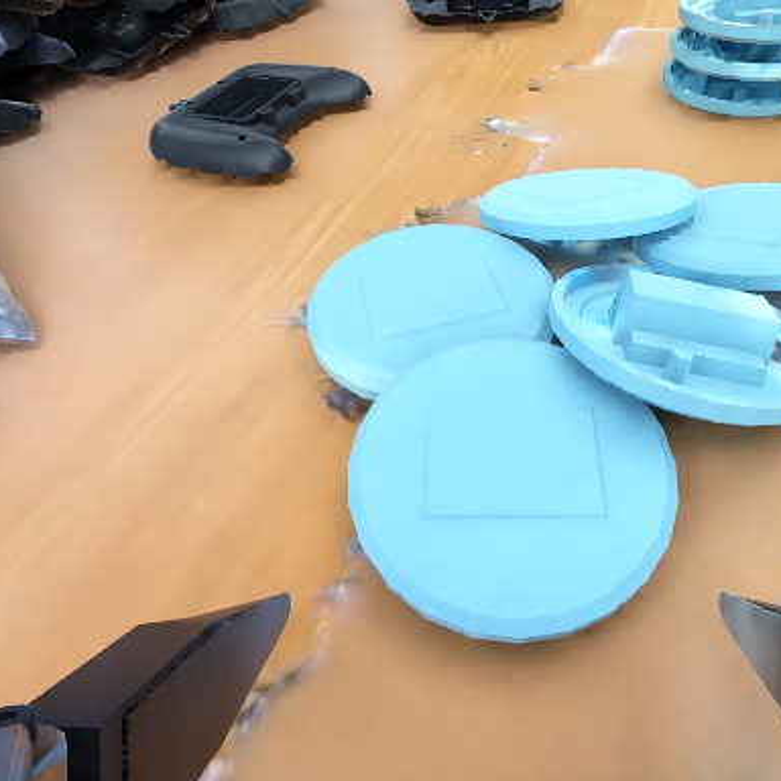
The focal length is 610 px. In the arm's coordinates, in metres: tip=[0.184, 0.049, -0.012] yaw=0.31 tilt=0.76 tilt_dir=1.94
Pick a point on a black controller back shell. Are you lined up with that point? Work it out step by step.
Black controller back shell: at (257, 98)
Where the gripper would land if lowered straight down: (505, 626)
Gap right in the picture ≈ -0.141 m
Gap up in the picture ≈ 0.318 m
Picture right, in the arm's axes = (cos(yaw), sin(yaw)) = (cos(0.31), sin(0.31)) = (0.952, 0.305)
Picture up, in the arm's axes = (-sin(yaw), cos(yaw)) = (-0.305, 0.952)
Move = gap right × picture right + gap up × picture up = -0.141 × (0.952, 0.305) + 0.318 × (-0.305, 0.952) = (-0.231, 0.260) m
New position = tip + move = (0.184, 0.049) + (-0.231, 0.260) = (-0.047, 0.309) m
Distance to move = √((-0.231)² + 0.260²) = 0.348 m
Lined up (within 0.02 m)? 0.348 ≥ 0.02, so no
